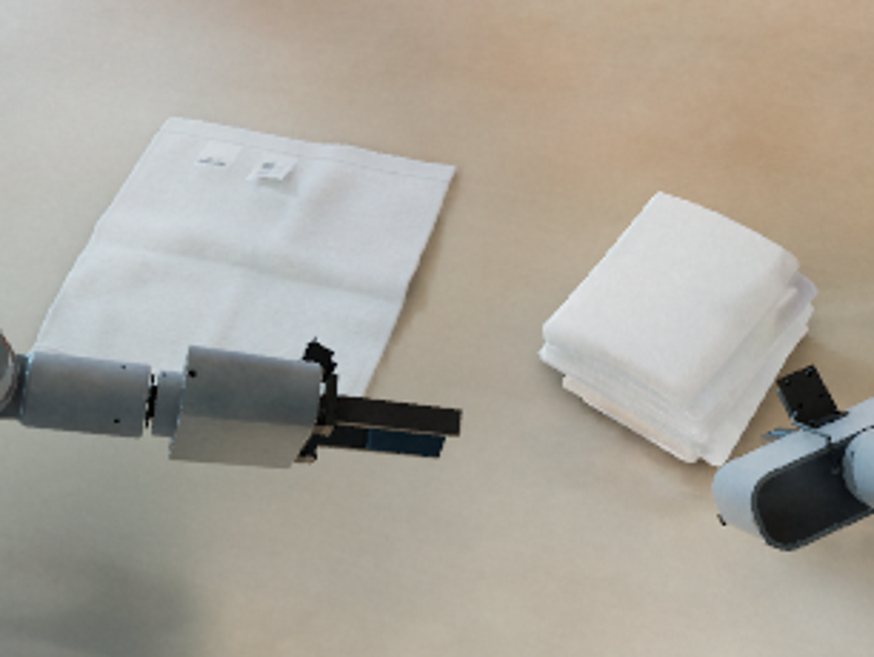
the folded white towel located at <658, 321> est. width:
0.5 ft
